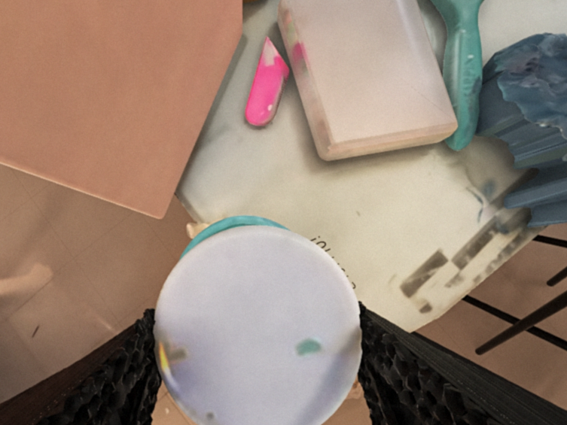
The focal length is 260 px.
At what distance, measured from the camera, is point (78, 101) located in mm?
69

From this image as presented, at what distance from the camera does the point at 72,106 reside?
0.221 ft

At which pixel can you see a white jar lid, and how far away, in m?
[223,345], 0.079 m

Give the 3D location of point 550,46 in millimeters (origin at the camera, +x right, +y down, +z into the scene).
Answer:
(174, -111, 210)

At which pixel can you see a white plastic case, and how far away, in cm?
(358, 103), 18.4 cm

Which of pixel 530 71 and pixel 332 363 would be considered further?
pixel 530 71

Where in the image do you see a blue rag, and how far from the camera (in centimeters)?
(552,88), 18.8 centimeters

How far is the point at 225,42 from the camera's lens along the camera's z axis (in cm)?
17.3

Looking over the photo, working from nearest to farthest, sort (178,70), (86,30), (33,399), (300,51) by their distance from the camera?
(33,399), (86,30), (178,70), (300,51)

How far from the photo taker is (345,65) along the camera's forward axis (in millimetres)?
186

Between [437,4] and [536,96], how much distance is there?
0.336 feet

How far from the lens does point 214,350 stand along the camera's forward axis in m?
0.078

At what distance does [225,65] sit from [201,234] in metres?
0.141

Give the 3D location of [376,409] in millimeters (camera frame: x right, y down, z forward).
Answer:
(25, 57, 78)

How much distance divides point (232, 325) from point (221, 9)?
0.169m

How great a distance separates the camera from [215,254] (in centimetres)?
8.2

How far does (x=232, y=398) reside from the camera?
78 mm

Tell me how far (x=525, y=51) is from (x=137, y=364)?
0.279 metres

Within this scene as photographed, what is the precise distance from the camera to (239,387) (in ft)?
0.257

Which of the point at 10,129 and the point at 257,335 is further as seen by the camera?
the point at 257,335
